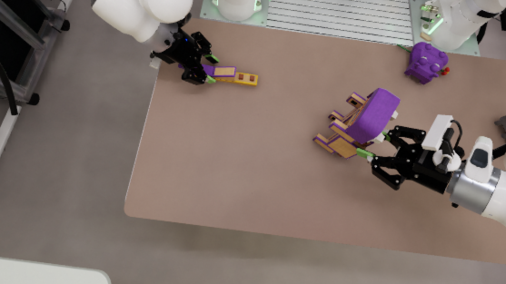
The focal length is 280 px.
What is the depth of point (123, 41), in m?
1.83
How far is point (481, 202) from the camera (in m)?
0.47
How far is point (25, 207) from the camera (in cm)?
144.8
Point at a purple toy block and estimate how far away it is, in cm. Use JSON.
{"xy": [382, 107], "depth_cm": 56.1}
